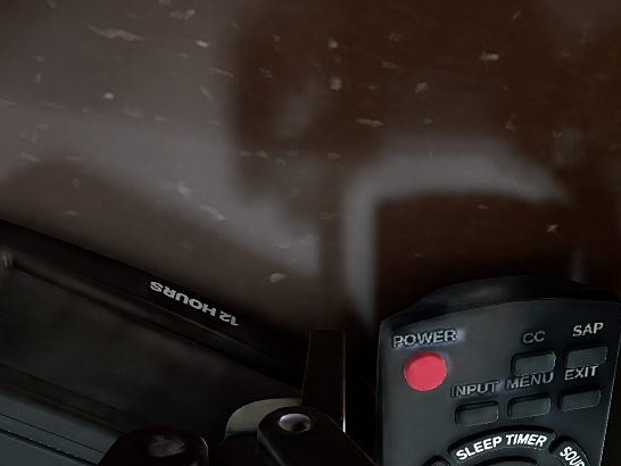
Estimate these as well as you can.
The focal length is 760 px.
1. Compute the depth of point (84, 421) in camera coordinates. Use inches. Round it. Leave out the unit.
5
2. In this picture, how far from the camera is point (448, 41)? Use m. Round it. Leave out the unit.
0.14
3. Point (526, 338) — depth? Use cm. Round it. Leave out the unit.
14
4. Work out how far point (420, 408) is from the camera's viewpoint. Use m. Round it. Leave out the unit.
0.15
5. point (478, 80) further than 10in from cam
no
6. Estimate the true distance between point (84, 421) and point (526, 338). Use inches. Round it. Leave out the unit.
3
